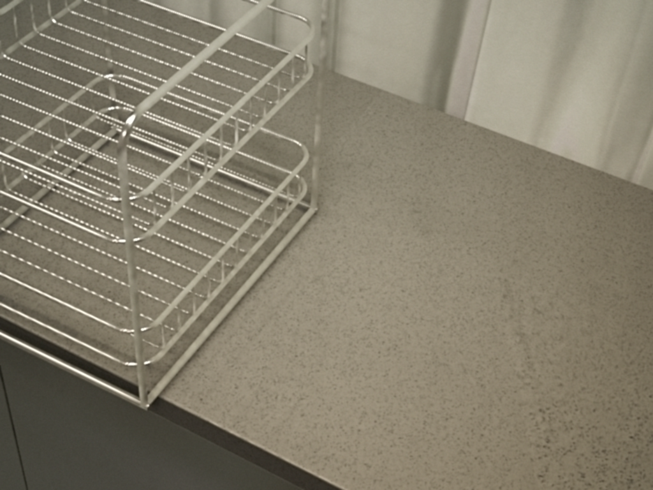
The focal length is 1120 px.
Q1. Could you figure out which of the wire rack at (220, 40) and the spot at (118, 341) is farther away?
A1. the spot at (118, 341)

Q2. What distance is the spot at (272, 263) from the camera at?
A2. 1.32 m

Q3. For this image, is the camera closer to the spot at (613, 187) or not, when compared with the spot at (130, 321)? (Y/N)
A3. N

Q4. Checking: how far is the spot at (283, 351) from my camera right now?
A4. 1.22 m

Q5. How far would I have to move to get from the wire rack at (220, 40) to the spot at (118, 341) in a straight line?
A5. 0.38 m

